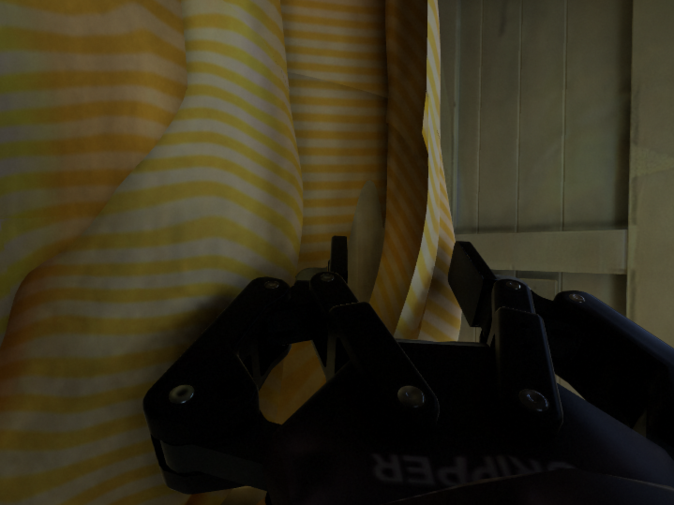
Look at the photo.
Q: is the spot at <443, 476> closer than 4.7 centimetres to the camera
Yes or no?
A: No.
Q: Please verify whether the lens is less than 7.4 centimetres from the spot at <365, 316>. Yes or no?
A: No.
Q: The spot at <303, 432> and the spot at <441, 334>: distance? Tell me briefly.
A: The straight-line distance between the spot at <303, 432> and the spot at <441, 334> is 11.3 centimetres.
